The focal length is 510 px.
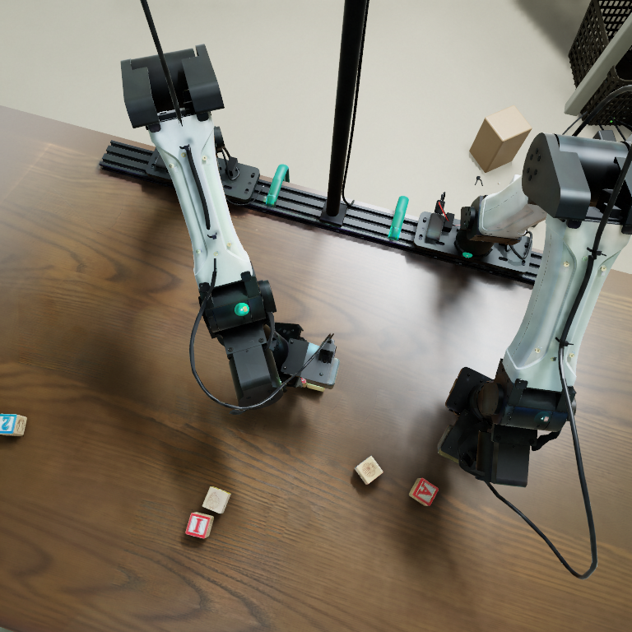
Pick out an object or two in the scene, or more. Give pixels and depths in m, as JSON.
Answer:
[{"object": "alphabet block", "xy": [369, 471], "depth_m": 0.765}]

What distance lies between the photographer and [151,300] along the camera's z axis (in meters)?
0.88

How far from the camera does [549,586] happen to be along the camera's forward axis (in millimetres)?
745

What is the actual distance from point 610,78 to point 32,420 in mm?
1979

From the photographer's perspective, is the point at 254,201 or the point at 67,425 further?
the point at 254,201

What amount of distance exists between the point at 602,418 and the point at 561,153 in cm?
53.1

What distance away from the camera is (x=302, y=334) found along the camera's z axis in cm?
86.5

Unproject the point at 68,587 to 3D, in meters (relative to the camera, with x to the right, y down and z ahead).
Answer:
(-0.357, 0.391, 0.733)

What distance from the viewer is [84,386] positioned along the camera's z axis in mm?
829

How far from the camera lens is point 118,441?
0.80m

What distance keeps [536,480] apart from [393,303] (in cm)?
36.1

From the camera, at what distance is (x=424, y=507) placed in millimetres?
777

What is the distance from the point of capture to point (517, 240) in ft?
2.45

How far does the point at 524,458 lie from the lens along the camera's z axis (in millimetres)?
590

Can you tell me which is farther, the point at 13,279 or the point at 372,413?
the point at 13,279

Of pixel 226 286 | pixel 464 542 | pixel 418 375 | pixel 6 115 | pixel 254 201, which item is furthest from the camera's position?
pixel 6 115

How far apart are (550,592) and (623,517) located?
0.541 ft

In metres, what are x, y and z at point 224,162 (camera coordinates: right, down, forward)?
(-0.168, -0.281, 0.930)
